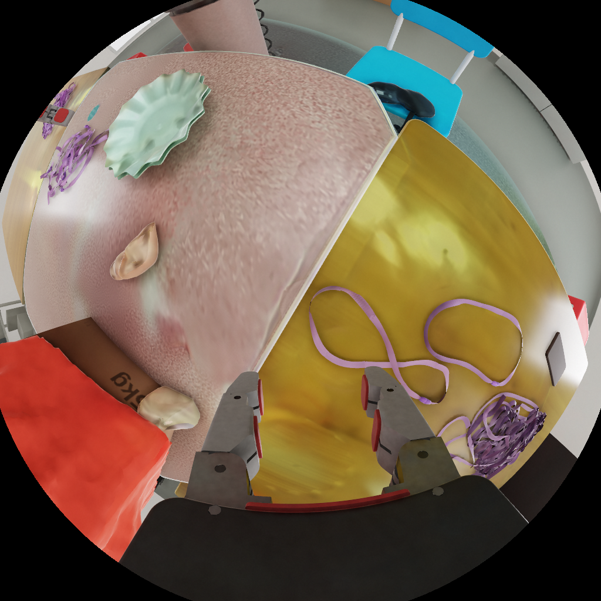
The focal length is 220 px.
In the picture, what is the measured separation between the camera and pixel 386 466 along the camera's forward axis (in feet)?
0.35

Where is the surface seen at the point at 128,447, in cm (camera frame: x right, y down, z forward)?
(-18.9, 16.2, 15.0)

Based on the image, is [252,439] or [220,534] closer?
[220,534]

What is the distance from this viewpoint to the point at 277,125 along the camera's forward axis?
0.686ft

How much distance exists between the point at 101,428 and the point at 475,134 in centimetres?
184.3

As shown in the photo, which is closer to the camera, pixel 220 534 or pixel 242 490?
pixel 220 534

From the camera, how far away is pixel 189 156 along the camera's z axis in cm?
22.2

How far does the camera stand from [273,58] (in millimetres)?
187

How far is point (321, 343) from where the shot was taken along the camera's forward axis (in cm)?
26.3

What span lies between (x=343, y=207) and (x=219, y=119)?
0.21 m

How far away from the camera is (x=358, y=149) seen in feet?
0.68

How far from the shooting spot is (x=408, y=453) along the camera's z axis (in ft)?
0.27

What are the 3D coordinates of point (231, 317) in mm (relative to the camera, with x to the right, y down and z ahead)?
(-81, 20, 250)

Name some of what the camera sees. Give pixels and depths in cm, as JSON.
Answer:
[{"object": "pale green fluted dish", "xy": [159, 110], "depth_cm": 20.3}, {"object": "purple ribbon", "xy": [496, 311], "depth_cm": 24.1}, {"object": "purple ribbons", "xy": [336, 361], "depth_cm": 26.8}]

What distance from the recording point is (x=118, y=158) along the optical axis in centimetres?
20.2

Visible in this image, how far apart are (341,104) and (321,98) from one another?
27 mm

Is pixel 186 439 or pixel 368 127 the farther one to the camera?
pixel 186 439

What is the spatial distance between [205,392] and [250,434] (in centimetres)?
19.7
